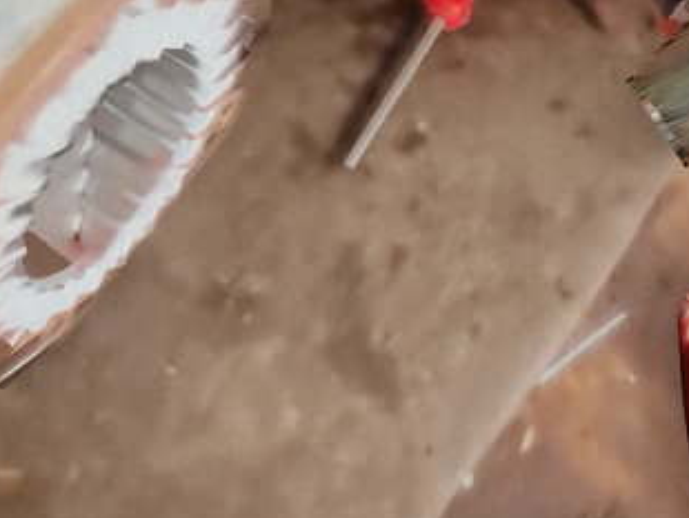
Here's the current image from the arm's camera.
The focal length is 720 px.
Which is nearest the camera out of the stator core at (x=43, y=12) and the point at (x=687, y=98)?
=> The stator core at (x=43, y=12)
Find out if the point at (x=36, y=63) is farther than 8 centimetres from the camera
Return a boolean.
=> True
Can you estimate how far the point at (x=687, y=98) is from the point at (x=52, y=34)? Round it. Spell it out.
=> Twenty-one centimetres
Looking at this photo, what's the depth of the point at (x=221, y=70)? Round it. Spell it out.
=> Nineteen centimetres
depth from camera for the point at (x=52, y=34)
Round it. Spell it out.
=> Eleven centimetres
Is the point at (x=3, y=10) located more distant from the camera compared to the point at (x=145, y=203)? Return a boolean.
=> False
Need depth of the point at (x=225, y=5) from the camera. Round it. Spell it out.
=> Sixteen centimetres
